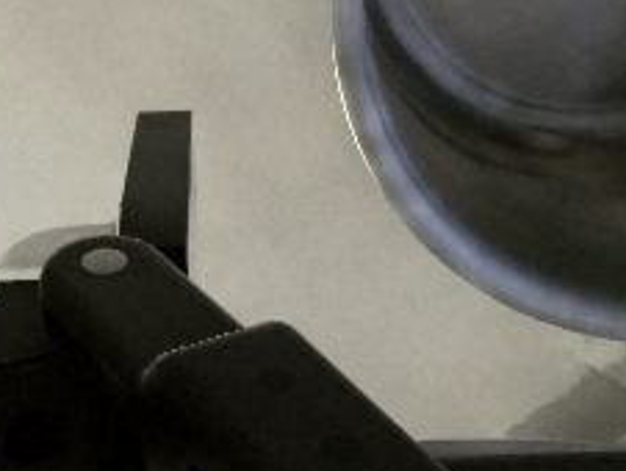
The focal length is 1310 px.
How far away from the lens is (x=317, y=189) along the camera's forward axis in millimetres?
345

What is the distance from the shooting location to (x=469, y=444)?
101 millimetres

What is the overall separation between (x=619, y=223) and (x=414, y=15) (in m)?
0.069

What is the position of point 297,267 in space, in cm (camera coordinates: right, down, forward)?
(-0.4, 0.8, 35.5)

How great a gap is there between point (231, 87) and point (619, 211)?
0.099 m

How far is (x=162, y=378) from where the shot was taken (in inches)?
3.81

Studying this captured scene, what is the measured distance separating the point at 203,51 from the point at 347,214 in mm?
60

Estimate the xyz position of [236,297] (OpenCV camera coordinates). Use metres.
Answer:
(-0.021, 0.017, 0.358)

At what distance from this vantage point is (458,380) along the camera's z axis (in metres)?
0.378

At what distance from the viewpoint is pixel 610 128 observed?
0.338m

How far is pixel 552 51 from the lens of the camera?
1.074ft

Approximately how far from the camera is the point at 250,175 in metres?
0.341

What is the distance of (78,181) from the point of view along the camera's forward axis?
336 millimetres

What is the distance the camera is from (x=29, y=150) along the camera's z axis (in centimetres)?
33.1

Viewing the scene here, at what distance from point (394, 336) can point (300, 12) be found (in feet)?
0.324

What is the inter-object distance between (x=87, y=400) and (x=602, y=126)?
9.66 inches

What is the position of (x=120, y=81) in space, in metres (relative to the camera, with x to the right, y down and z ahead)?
(-0.048, -0.039, 0.325)
